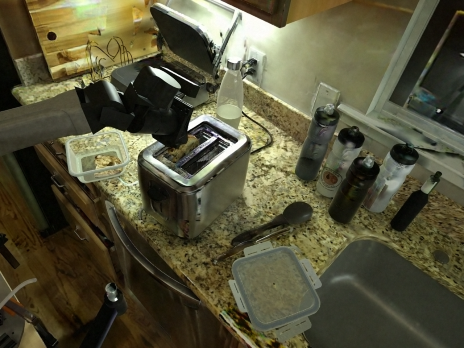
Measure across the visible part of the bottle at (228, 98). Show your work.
Physical size ≈ 8.3 cm
Edges: (217, 97), (243, 100)
Size in the image = √((243 - 217)² + (100 - 97)²) = 26 px
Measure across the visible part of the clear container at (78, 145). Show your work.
Physical size ≈ 16.3 cm
Edges: (67, 162), (127, 151)
Size in the image = √((127 - 67)² + (162 - 151)²) = 61 px
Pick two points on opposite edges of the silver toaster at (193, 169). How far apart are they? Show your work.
Physical size ≈ 31.5 cm
Edges: (148, 214), (235, 129)
Size in the image = √((235 - 148)² + (214 - 129)²) = 122 px
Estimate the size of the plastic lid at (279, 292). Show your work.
Physical size ≈ 21.2 cm
Edges: (233, 262), (313, 314)
Size in the image = √((313 - 233)² + (314 - 262)²) = 95 px
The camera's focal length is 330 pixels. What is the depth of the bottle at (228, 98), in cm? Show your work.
Depth = focal length · physical size / size in the image = 330 · 8.3 / 26 = 105.3 cm
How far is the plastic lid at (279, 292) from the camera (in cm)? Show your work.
Depth = focal length · physical size / size in the image = 330 · 21.2 / 95 = 73.6 cm
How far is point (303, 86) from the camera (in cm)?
107.2
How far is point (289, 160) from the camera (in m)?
1.088
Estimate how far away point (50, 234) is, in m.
1.819
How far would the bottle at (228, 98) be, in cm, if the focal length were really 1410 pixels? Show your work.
Depth = focal length · physical size / size in the image = 1410 · 8.3 / 26 = 450.1 cm
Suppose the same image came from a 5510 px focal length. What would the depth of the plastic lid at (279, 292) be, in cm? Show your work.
Depth = focal length · physical size / size in the image = 5510 · 21.2 / 95 = 1229.6 cm
